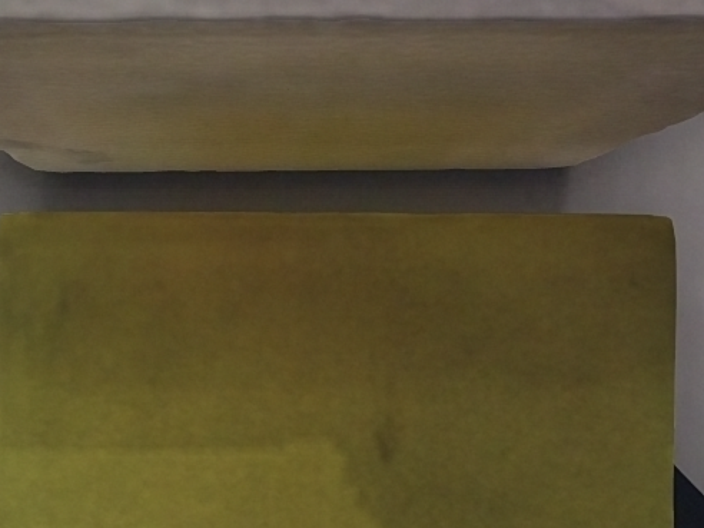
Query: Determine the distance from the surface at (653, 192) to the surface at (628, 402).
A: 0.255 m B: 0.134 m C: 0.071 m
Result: C
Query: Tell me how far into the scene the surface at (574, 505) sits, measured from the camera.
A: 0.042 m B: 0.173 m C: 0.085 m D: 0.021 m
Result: C
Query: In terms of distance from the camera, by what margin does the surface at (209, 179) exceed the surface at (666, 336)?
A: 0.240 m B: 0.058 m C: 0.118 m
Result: B
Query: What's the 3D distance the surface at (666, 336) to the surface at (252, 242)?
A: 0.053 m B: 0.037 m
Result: B
